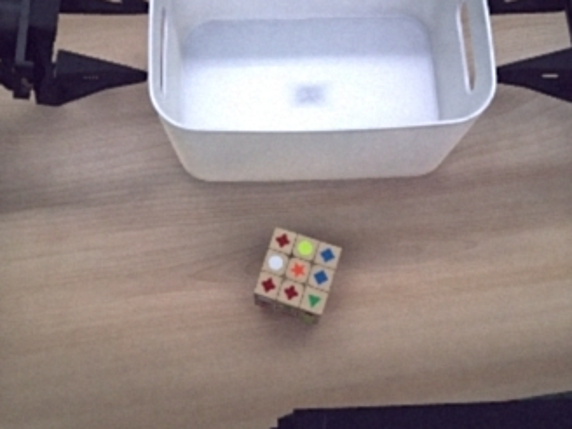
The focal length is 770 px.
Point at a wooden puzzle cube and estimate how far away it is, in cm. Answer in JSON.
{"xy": [292, 278], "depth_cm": 61.2}
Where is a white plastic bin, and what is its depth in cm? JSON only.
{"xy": [386, 70], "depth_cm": 73.6}
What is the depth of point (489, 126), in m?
0.722
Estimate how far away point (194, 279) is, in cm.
66.8
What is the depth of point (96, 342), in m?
0.648
